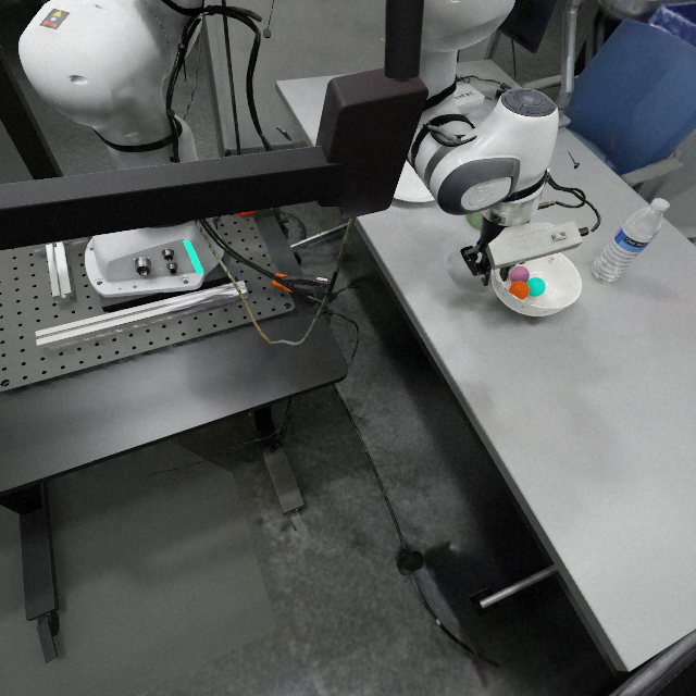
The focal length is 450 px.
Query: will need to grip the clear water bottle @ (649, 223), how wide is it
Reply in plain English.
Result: 6.1 cm
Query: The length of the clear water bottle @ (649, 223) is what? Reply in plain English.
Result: It comes to about 17.5 cm.
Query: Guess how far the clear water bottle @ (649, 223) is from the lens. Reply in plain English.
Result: Roughly 85.6 cm.
